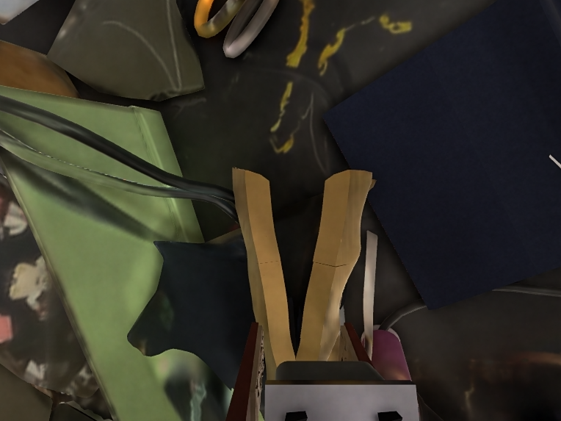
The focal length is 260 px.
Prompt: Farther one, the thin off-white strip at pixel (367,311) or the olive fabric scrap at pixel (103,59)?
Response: The olive fabric scrap

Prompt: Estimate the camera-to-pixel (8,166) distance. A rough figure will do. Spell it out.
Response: Eleven centimetres

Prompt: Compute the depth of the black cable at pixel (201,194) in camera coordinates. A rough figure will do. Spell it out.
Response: Thirteen centimetres

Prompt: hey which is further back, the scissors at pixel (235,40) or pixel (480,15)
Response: The scissors at pixel (235,40)

